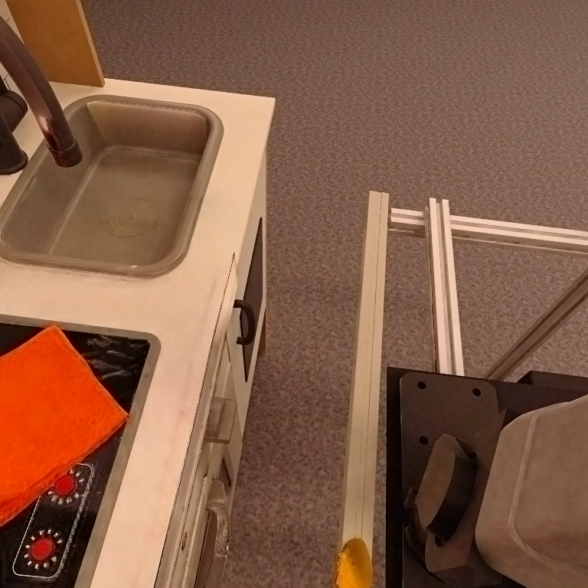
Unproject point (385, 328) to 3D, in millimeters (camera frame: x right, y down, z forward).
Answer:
(221, 84, 1133)

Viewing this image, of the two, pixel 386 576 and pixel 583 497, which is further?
pixel 386 576

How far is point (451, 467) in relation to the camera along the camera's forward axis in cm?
19.7

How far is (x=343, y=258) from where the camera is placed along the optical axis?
1.24 meters

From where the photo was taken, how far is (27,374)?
1.138 ft

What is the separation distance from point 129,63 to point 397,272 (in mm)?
1234

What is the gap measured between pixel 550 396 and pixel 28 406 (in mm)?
387

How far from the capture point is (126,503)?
0.31m

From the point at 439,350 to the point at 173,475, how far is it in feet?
0.73

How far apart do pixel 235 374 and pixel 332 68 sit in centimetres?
149.0

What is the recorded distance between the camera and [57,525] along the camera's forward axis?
298 mm

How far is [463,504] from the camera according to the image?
0.18 m

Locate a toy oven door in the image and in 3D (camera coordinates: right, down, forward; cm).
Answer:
(223,457), at (-8.0, 18.5, 53.1)

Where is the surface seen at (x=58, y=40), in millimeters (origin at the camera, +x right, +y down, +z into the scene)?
(-256, -275, 511)

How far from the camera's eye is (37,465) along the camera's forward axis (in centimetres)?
31.3

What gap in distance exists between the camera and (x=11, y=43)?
30.9 cm

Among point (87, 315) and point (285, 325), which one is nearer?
point (87, 315)

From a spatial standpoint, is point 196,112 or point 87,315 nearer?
point 87,315
